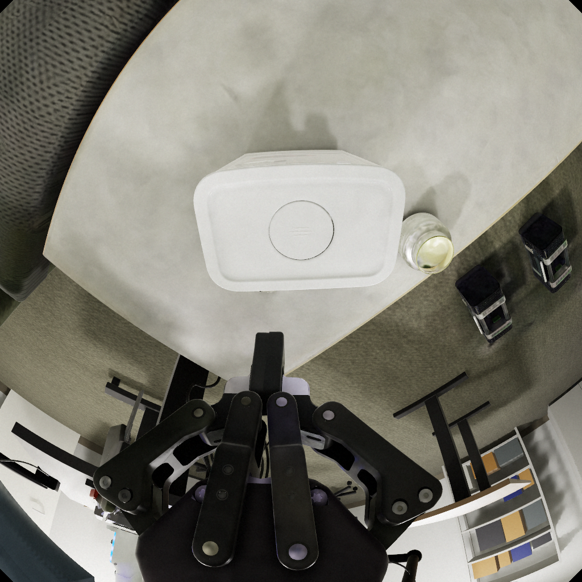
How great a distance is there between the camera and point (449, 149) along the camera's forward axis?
11.97 inches

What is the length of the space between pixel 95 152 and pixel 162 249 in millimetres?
185

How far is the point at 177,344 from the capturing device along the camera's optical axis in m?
0.51

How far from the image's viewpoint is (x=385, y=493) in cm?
7.0

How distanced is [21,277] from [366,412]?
1742mm

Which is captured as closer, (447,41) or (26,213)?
(447,41)

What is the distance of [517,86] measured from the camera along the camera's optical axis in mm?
229

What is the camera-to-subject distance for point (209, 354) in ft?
1.73

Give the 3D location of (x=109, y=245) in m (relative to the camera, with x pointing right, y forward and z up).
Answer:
(-0.294, 0.381, 0.074)

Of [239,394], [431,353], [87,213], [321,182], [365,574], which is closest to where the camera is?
[365,574]

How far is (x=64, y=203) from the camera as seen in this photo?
0.33m

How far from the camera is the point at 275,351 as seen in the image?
0.419ft

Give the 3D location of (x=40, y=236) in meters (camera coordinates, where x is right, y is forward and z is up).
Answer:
(-0.580, 0.446, 0.125)

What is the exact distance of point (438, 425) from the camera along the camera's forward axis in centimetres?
128.0

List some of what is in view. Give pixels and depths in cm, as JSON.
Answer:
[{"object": "black equipment", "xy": [548, 234], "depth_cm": 69.6}, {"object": "candle jar", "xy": [420, 253], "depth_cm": 34.8}]

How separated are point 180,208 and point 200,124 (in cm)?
12.0

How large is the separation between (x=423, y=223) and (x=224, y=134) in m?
0.28

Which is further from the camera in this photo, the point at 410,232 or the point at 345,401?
the point at 345,401
